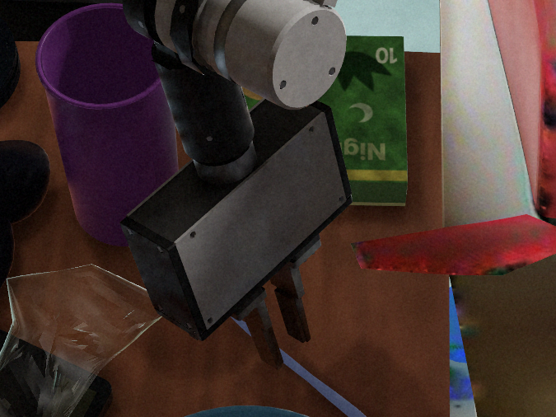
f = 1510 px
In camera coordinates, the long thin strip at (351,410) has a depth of 101.2 cm.
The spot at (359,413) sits 101.1 cm from the camera.
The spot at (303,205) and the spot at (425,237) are 14.8 cm apart.
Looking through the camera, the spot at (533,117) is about 80.1 cm away.
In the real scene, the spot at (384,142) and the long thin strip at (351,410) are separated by 21.2 cm, point to point.
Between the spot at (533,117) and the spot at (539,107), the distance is 2.9 cm.
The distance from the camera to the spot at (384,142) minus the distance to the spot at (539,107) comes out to 33.9 cm.
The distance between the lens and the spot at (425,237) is 80.6 cm.
